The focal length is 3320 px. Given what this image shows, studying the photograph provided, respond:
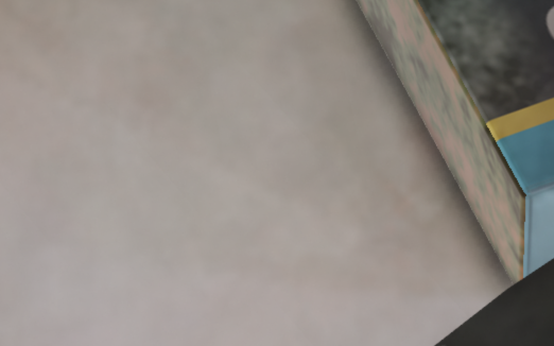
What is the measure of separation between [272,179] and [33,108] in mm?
34

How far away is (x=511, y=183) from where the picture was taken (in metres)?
0.406

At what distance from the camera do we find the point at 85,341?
428 mm

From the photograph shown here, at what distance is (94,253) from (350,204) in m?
0.034

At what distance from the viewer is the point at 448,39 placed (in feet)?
1.357

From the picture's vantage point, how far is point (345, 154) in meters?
0.440

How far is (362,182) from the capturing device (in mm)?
438

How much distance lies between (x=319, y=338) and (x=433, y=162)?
0.030 m

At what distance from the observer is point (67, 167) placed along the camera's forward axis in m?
0.442

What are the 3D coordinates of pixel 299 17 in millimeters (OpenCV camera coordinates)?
(3, -21, 451)

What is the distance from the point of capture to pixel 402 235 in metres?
0.434

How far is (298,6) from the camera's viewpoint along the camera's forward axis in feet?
1.484

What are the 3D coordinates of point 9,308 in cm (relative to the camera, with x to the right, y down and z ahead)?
(-3.5, 1.8, 43.1)

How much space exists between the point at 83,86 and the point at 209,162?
0.84 inches

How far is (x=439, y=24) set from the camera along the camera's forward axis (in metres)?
0.415

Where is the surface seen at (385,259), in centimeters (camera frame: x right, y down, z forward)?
(1.4, 1.1, 43.2)
